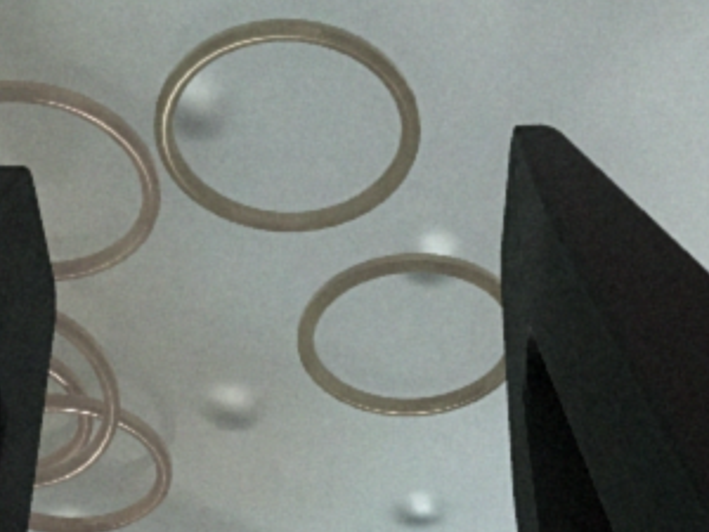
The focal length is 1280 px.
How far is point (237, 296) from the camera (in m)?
0.109
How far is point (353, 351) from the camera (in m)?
0.114
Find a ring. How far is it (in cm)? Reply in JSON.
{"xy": [384, 185], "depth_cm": 9.8}
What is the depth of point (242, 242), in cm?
10.5
